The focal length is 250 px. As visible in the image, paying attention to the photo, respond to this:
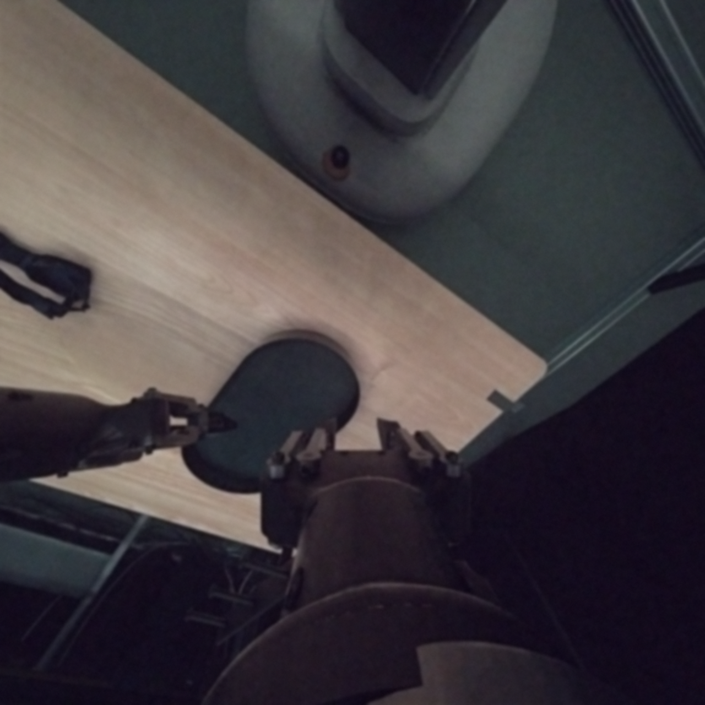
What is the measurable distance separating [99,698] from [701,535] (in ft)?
5.65

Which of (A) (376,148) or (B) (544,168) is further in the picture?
(B) (544,168)

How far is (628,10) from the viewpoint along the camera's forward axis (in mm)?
610

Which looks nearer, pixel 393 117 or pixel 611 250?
pixel 393 117

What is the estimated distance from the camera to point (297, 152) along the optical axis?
21.54 inches

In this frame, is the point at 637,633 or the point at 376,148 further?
the point at 637,633

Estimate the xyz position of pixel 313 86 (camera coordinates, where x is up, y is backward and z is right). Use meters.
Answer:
(0.513, -0.486, -0.075)

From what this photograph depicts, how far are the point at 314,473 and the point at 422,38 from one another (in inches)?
19.13

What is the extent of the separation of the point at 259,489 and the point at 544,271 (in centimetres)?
110.8

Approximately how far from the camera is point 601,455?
100.6 cm

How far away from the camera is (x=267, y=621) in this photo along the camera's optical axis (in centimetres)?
112.8

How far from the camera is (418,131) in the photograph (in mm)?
510

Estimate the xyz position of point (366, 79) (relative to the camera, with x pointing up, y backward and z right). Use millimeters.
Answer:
(466, -430, 24)

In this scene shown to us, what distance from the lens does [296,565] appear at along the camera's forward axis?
6.6 cm

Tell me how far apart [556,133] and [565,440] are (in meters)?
1.14

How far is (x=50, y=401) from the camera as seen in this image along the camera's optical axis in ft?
0.46

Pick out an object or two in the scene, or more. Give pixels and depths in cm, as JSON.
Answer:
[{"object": "dark blue bow tie", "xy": [72, 275], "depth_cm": 25.7}]

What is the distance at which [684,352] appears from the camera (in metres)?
0.97
